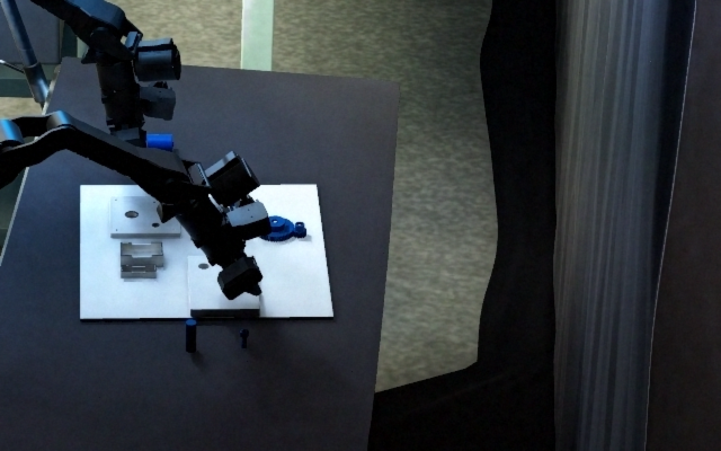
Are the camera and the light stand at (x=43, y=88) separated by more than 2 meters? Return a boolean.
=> true
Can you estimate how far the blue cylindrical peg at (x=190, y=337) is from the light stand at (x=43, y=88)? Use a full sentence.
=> The real-world distance between the light stand at (x=43, y=88) and the blue cylindrical peg at (x=190, y=337) is approximately 0.89 meters.
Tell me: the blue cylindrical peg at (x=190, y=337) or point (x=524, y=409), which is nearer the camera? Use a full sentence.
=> The blue cylindrical peg at (x=190, y=337) and point (x=524, y=409) differ in depth, and the closer of them is the blue cylindrical peg at (x=190, y=337).
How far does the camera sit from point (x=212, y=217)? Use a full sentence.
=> Point (x=212, y=217) lies at roughly 4.20 meters from the camera.
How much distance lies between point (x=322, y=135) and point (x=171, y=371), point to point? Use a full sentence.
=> The Euclidean distance from point (x=322, y=135) to point (x=171, y=371) measures 0.73 meters.
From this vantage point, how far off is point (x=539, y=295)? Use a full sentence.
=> The distance from the camera to point (x=539, y=295) comes out to 5.95 meters.
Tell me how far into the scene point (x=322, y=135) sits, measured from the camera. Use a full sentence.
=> Point (x=322, y=135) has a depth from the camera of 4.80 meters.
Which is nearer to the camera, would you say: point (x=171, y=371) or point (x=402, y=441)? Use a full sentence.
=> Between point (x=402, y=441) and point (x=171, y=371), the nearer to the camera turns out to be point (x=171, y=371).
